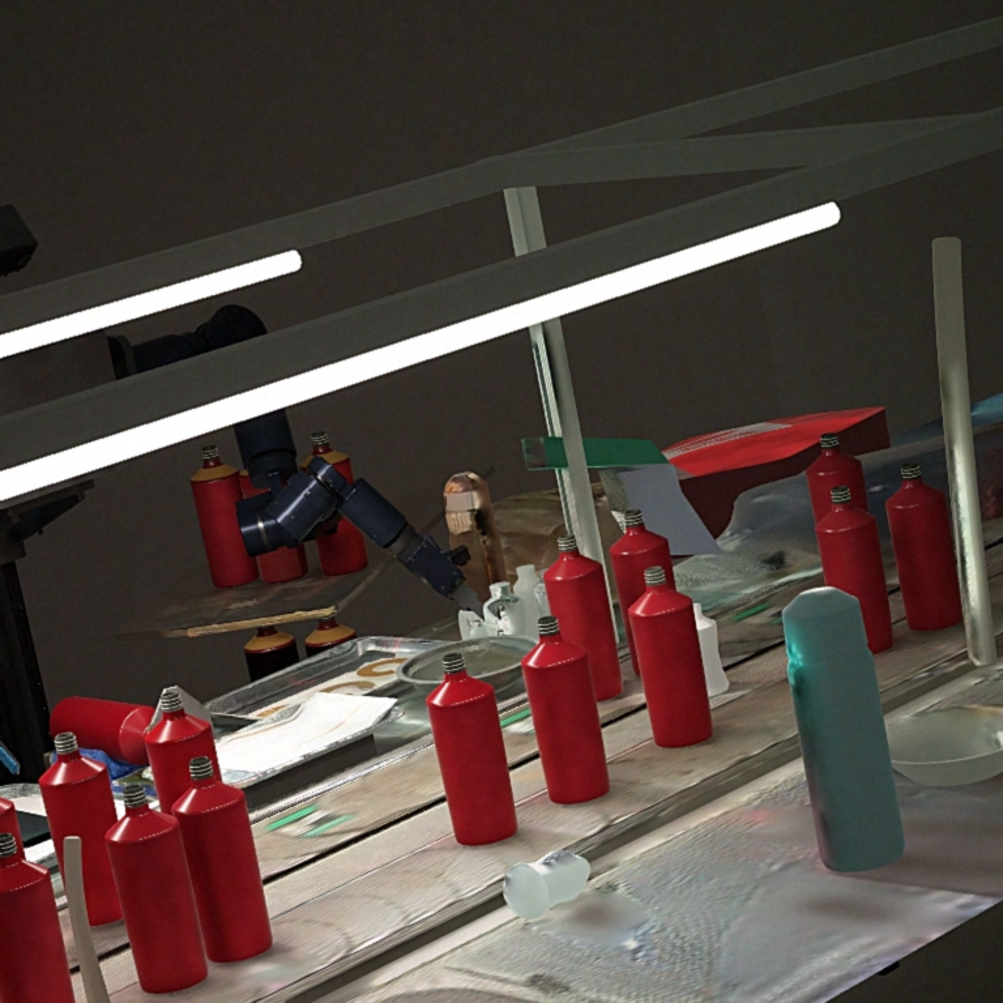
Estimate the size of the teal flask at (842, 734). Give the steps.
True span ≈ 29.8 cm
Endpoints: (816, 587), (866, 870)
Span in pixels = √((866 - 816)² + (870 - 587)²) = 287 px
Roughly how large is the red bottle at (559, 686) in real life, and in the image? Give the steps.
True span ≈ 21.9 cm
Endpoints: (546, 616), (583, 802)
Span in pixels = √((583 - 546)² + (802 - 616)²) = 190 px
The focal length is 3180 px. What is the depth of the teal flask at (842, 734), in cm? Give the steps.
Depth = focal length × true span / span in pixels = 3180 × 29.8 / 287 = 330.2 cm
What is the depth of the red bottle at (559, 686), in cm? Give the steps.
Depth = focal length × true span / span in pixels = 3180 × 21.9 / 190 = 366.5 cm
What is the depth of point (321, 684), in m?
4.46
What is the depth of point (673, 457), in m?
4.89
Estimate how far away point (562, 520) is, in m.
4.69
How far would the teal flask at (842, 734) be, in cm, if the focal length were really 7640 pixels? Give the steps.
Depth = focal length × true span / span in pixels = 7640 × 29.8 / 287 = 793.3 cm
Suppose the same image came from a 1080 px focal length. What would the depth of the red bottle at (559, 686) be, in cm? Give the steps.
Depth = focal length × true span / span in pixels = 1080 × 21.9 / 190 = 124.5 cm
